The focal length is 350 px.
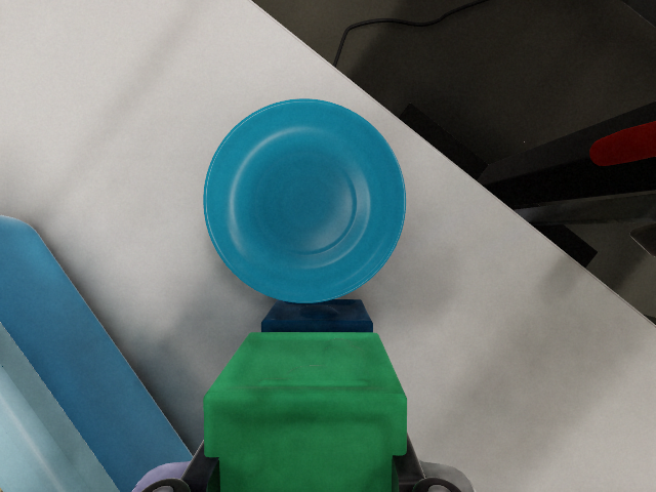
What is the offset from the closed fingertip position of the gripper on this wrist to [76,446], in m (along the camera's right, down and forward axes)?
(-0.093, 0.015, 0.014)

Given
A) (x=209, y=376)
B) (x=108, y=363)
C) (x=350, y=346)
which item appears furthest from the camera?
(x=209, y=376)

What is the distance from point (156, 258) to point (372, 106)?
0.544 feet

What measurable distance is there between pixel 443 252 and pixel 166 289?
17.7cm

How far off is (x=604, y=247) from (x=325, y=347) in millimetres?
1024

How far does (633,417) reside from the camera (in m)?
0.22

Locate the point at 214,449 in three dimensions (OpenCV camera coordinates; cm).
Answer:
(-2.9, 5.3, 9.0)

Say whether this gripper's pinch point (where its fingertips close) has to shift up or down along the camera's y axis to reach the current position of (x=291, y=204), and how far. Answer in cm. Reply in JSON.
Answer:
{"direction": "up", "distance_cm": 8.4}

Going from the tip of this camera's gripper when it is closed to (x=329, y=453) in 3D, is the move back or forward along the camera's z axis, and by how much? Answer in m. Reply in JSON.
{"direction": "back", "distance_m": 0.031}

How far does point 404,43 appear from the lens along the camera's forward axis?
85.0cm

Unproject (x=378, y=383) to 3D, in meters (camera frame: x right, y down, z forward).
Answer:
(0.014, 0.039, 0.098)

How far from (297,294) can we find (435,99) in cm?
83.4

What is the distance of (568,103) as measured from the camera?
0.86m

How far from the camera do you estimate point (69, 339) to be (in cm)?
18.4

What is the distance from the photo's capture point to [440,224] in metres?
0.22

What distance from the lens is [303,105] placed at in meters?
0.16

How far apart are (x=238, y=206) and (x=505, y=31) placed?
972 mm

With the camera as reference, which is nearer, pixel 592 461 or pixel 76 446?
pixel 76 446

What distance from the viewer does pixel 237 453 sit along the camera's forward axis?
91 mm

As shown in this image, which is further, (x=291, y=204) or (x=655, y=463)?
(x=655, y=463)

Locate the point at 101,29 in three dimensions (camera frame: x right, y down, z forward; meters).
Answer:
(-0.139, -0.133, 0.212)

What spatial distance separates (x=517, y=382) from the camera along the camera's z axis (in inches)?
8.75

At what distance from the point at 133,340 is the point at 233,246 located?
0.11 meters

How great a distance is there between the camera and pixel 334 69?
0.699 ft

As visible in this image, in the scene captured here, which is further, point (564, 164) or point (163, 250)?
point (564, 164)

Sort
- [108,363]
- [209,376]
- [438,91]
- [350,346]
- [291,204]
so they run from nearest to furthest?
[350,346]
[291,204]
[108,363]
[209,376]
[438,91]

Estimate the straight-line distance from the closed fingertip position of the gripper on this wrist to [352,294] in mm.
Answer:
106
